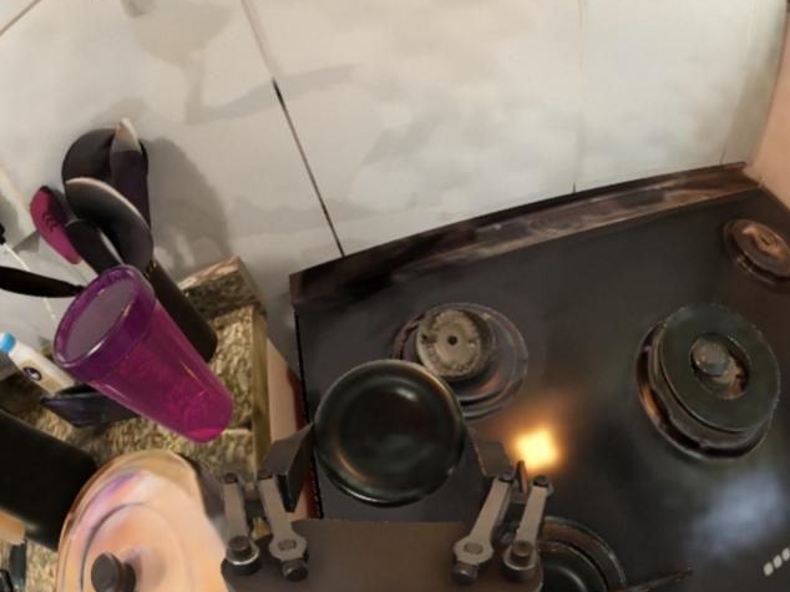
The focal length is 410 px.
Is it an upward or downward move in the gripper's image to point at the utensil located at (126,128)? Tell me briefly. Up, toward the utensil located at (126,128).
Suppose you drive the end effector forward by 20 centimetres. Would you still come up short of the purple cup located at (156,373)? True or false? False
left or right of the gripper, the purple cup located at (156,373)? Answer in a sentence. That's left.
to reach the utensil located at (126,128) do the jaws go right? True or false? False
